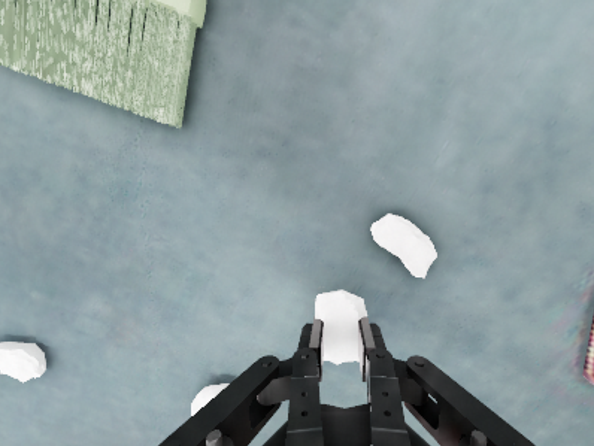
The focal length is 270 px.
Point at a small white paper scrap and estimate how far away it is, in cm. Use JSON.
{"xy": [8, 357], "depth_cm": 21.1}
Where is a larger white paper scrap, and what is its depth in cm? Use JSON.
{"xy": [338, 337], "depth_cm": 17.3}
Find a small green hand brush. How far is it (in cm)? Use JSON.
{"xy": [161, 78], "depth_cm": 16.6}
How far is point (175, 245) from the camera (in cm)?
20.3
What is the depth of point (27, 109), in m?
0.181
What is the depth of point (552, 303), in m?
0.212
